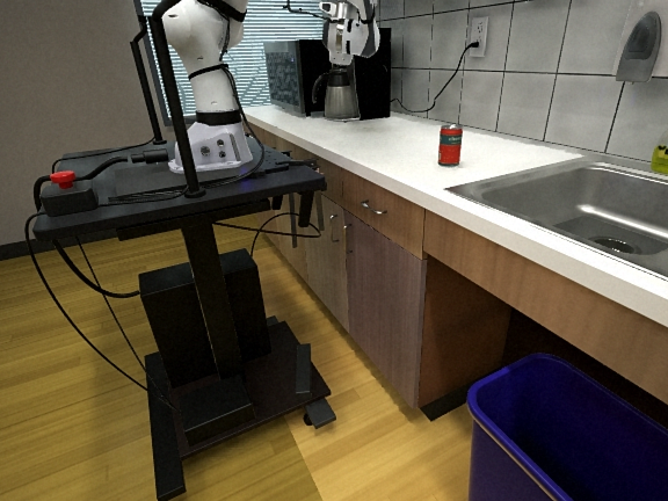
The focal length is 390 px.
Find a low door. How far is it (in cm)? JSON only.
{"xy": [383, 296], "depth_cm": 122.5}
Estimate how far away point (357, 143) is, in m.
1.319
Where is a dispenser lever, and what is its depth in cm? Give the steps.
Pixel: (641, 41)
Endpoints: (626, 43), (658, 53)
Size in the image = sqrt((658 - 626)**2 + (53 - 43)**2) = 34 px
Real size ~ 7.3 cm
Depth = focal length * real size / size in the image = 390 * 7.3 / 34 = 83.7 cm
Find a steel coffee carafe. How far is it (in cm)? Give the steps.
Pixel: (334, 101)
Endpoints: (327, 73), (336, 119)
Size in the image = sqrt((336 - 327)**2 + (119 - 73)**2) = 47 px
Real size ~ 19.9 cm
Depth = focal length * real size / size in the image = 390 * 19.9 / 47 = 165.1 cm
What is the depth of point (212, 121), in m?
0.994
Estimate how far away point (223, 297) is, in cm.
118.4
